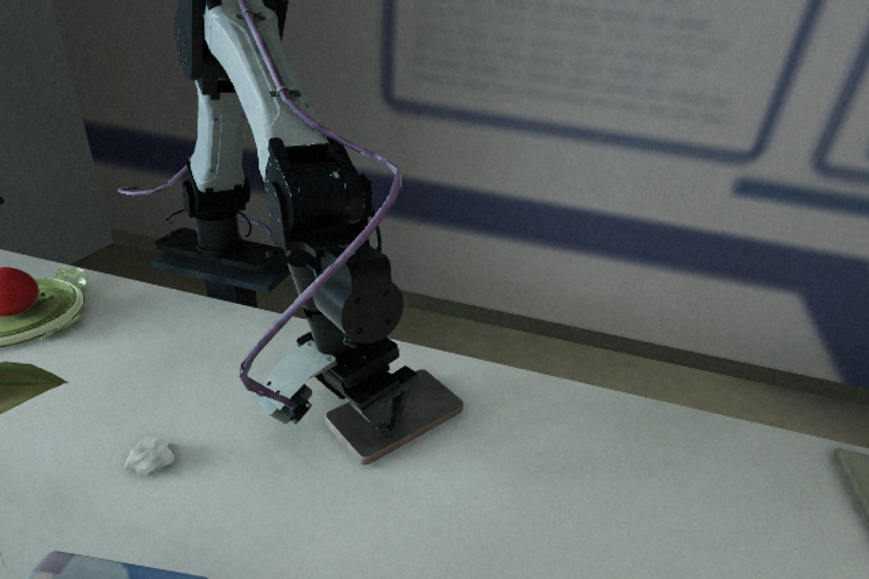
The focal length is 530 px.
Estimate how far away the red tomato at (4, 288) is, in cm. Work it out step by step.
Physical size ≈ 6.5 cm
Endpoints: (4, 267), (4, 317)
Size in pixels = 317 - 267 = 50 px
Distance = focal length · physical size / size in pixels = 530 · 6.5 / 50 = 68.9 cm
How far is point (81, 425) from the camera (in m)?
0.560
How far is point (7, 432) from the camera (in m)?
0.543
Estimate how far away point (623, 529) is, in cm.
51.4
